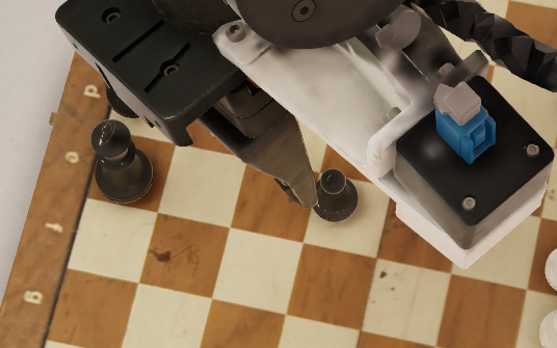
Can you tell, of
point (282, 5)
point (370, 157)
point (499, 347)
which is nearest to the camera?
point (282, 5)

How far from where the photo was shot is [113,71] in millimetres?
542

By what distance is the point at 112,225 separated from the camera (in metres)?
0.661

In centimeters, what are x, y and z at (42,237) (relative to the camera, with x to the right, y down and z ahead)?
(-8.0, 2.1, 66.1)

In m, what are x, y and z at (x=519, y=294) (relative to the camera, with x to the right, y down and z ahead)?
(0.079, 0.040, 0.646)

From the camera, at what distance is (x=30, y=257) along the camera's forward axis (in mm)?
659

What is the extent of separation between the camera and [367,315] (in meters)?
0.646

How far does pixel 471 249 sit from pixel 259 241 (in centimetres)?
15.9

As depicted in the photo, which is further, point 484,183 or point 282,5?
point 484,183

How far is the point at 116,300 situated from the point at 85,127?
6.3cm

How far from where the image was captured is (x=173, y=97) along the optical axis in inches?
20.83

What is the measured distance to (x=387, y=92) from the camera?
1.677 ft

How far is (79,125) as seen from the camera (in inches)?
26.54

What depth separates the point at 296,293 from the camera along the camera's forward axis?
2.133 feet

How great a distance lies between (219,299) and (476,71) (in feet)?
0.597

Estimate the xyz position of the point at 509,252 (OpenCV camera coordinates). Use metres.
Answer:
(0.077, 0.026, 0.651)

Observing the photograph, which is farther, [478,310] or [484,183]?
[478,310]

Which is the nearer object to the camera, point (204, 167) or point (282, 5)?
point (282, 5)

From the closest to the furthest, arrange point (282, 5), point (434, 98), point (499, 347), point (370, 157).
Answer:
1. point (282, 5)
2. point (434, 98)
3. point (370, 157)
4. point (499, 347)

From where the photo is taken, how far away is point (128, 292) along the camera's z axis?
2.143 feet

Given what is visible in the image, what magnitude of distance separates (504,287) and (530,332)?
1.7 centimetres

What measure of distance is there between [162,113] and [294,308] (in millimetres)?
141

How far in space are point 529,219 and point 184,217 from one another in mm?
115
